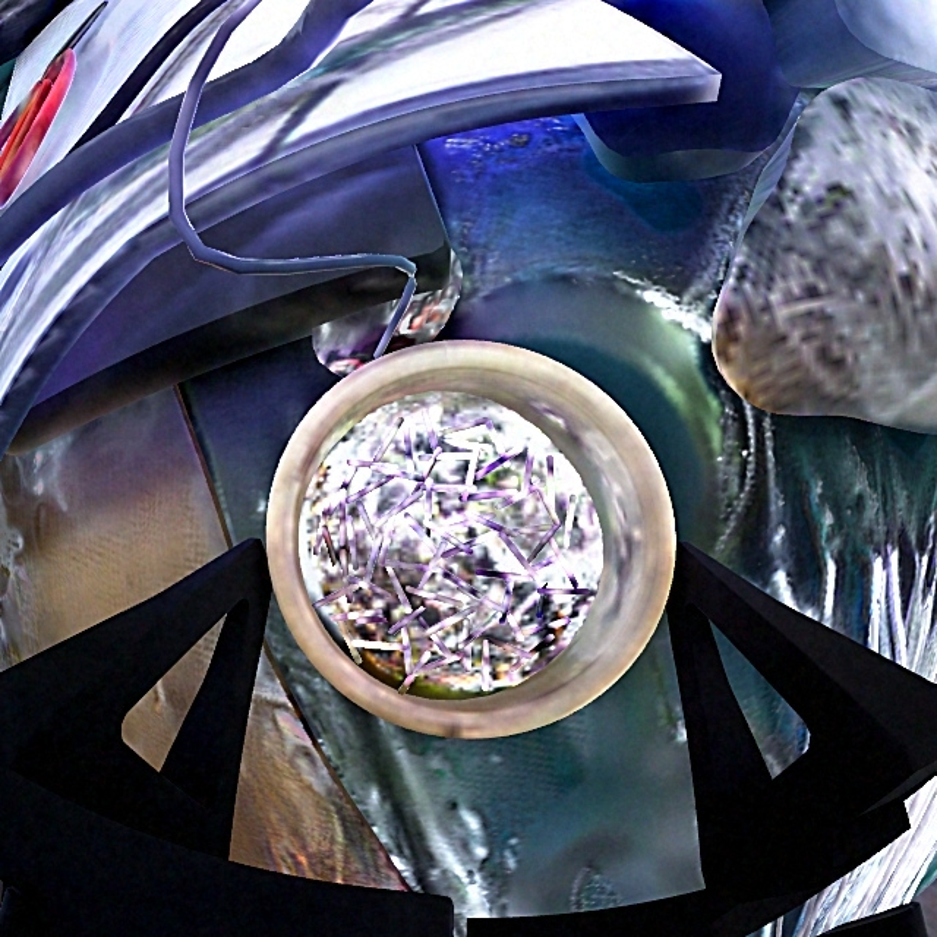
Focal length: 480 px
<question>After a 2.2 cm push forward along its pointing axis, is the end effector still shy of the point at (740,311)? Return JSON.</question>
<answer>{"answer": true}</answer>
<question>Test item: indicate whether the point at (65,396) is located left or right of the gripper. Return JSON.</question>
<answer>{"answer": "left"}</answer>
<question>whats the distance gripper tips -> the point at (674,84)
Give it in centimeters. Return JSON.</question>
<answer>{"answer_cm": 10.9}</answer>
